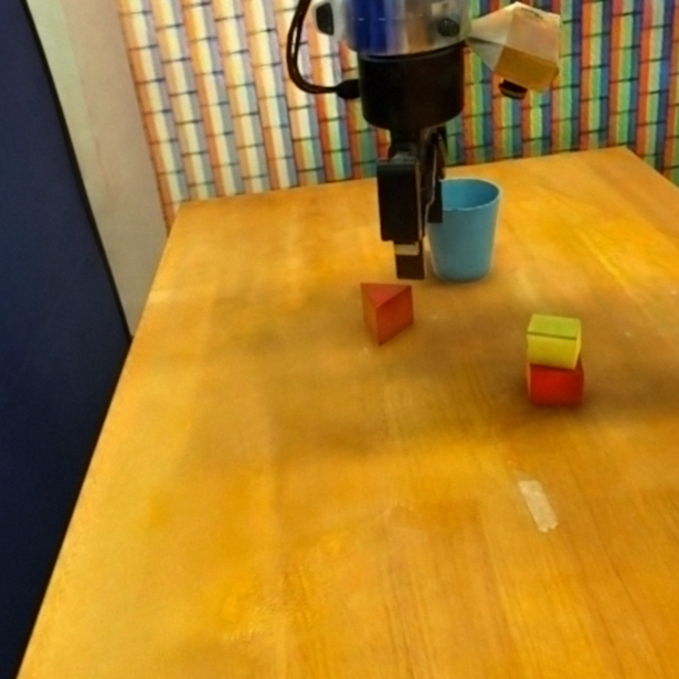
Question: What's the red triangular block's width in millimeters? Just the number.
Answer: 44

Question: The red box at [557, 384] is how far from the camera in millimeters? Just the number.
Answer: 517

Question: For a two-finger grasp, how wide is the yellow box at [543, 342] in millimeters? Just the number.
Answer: 40

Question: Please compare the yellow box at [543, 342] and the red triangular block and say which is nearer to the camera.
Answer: yellow box

